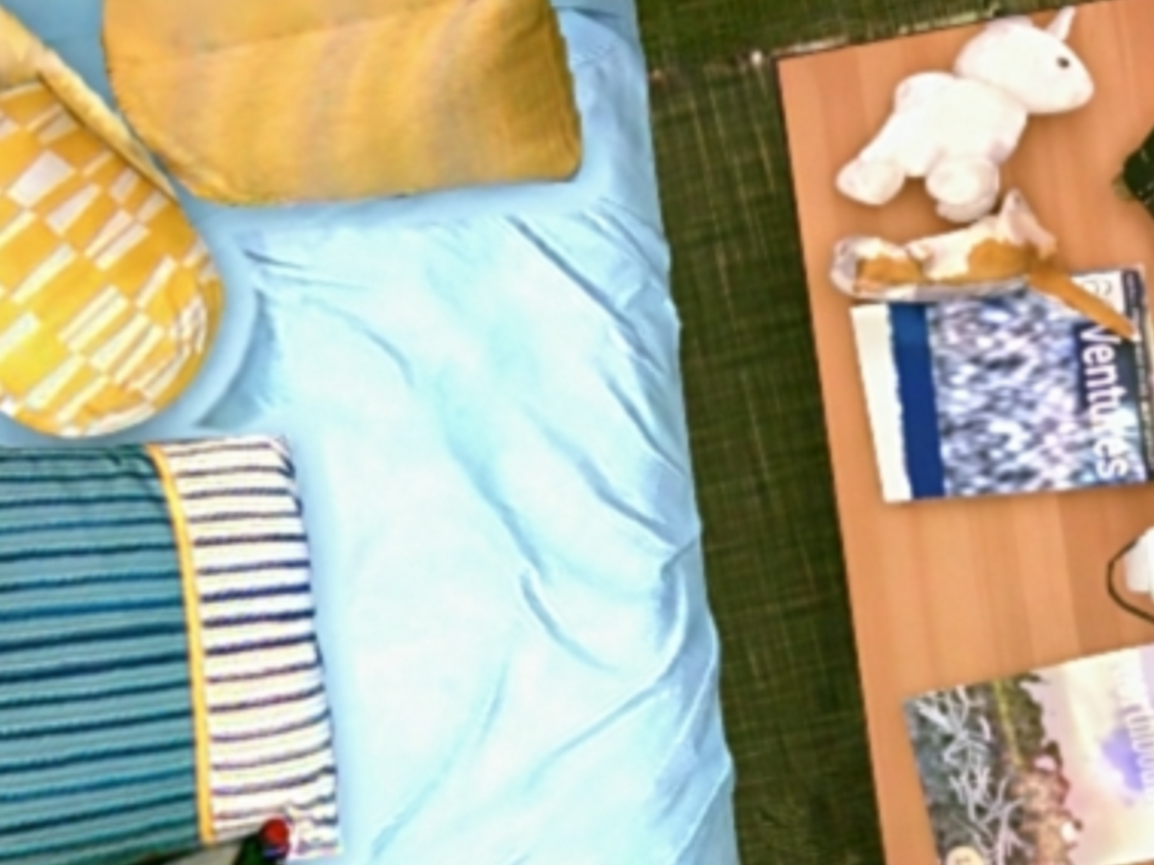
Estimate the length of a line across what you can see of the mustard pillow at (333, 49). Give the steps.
Real size ≈ 45.2 cm
Opposite edges: (107, 72), (560, 28)
Size in pixels = √((560 − 107)² + (72 − 28)²) = 455 px
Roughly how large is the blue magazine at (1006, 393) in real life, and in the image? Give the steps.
Real size ≈ 26.7 cm
Opposite edges: (870, 412), (1147, 375)
Size in pixels = √((1147 − 870)² + (412 − 375)²) = 279 px
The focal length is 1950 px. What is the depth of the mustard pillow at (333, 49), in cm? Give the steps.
Distance from the camera = focal length × real size ÷ size in pixels = 1950 × 45.2 ÷ 455 = 193.7 cm
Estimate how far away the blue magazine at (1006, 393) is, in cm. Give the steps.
Distance from the camera = focal length × real size ÷ size in pixels = 1950 × 26.7 ÷ 279 = 186.6 cm
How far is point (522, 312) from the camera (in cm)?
204.2
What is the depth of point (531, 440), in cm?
202.5
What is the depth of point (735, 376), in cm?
243.8
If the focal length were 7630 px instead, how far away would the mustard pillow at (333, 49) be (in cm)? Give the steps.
Distance from the camera = focal length × real size ÷ size in pixels = 7630 × 45.2 ÷ 455 = 758.0 cm
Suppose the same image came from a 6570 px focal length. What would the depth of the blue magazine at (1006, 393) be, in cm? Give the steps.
Distance from the camera = focal length × real size ÷ size in pixels = 6570 × 26.7 ÷ 279 = 628.7 cm
